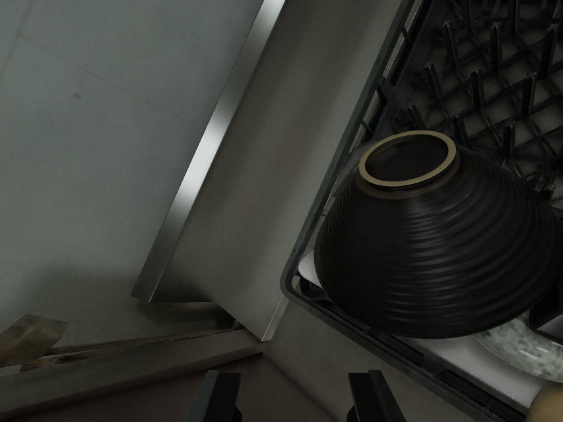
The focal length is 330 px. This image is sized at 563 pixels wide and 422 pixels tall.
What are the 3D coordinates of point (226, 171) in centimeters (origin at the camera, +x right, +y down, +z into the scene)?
(-8.1, -5.8, 49.3)

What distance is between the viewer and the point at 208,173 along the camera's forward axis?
1.546 feet

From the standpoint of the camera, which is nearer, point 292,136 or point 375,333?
point 375,333

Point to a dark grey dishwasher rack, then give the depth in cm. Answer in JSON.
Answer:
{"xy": [435, 370], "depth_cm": 33.5}

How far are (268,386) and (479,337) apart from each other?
29.4 cm

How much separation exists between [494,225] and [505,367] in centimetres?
12.6

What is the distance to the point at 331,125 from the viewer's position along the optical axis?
1.727ft

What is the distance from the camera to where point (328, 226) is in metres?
0.353

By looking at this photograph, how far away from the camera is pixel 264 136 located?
1.718 feet

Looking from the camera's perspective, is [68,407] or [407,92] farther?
[407,92]

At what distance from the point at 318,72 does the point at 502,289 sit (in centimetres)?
43.8

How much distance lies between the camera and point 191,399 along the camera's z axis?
37.7cm

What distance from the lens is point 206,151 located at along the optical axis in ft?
1.533

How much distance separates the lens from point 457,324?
25.8 cm

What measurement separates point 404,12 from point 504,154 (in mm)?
210

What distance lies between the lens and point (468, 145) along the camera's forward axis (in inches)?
16.38

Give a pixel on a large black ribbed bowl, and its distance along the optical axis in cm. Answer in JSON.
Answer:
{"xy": [470, 234], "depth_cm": 25.6}

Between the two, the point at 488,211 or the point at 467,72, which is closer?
the point at 488,211

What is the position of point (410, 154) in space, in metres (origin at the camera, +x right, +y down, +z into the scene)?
(0.119, -0.052, 0.304)
